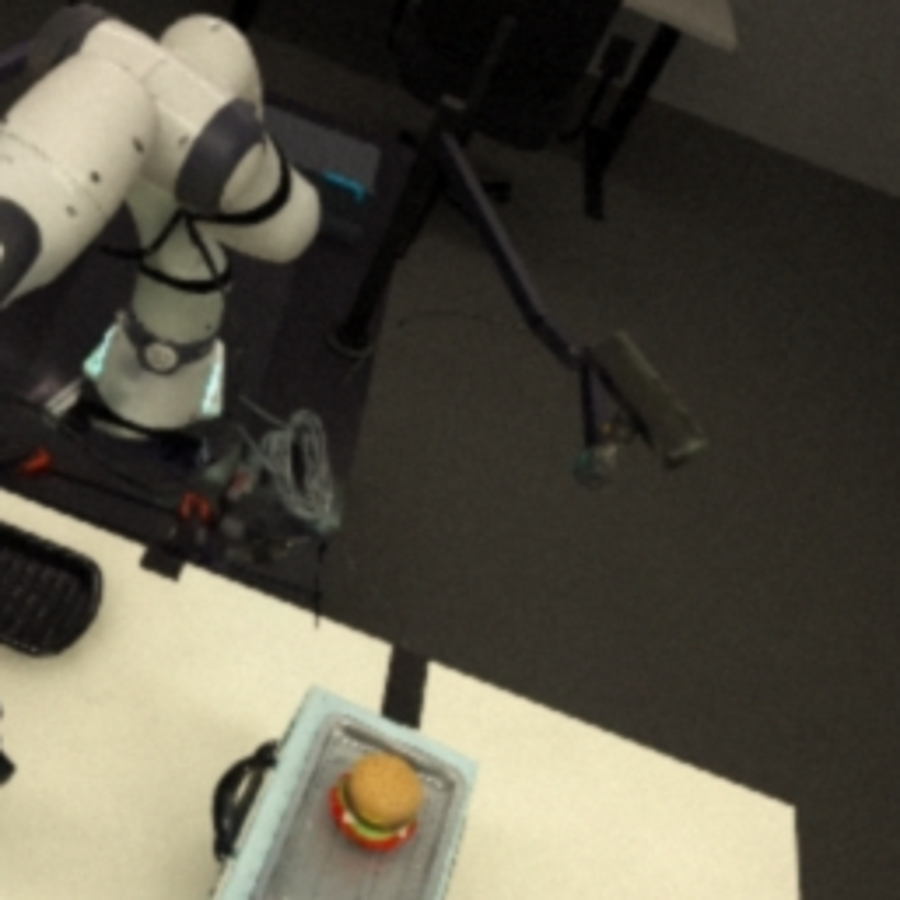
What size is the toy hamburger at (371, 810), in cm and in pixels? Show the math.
Real size ≈ 8.1 cm
Opposite edges: (346, 836), (412, 770)
Size in the image = sqrt((412 - 346)^2 + (836 - 770)^2) = 93 px
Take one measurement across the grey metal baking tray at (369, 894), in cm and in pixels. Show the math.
Real size ≈ 15.0 cm
Opposite edges: (283, 815), (440, 880)
Size in the image = sqrt((440 - 283)^2 + (880 - 815)^2) = 170 px
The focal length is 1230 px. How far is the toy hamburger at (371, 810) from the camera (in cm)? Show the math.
Distance = focal length * real size / size in the image = 1230 * 8.1 / 93 = 107.1 cm
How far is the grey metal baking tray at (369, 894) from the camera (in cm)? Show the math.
Distance = focal length * real size / size in the image = 1230 * 15.0 / 170 = 108.5 cm
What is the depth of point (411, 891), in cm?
107.9
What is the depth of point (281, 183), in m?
1.346
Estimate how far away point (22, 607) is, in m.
1.362
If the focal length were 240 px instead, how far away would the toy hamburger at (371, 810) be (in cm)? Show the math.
Distance = focal length * real size / size in the image = 240 * 8.1 / 93 = 20.9 cm
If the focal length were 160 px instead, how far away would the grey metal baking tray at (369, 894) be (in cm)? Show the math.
Distance = focal length * real size / size in the image = 160 * 15.0 / 170 = 14.1 cm
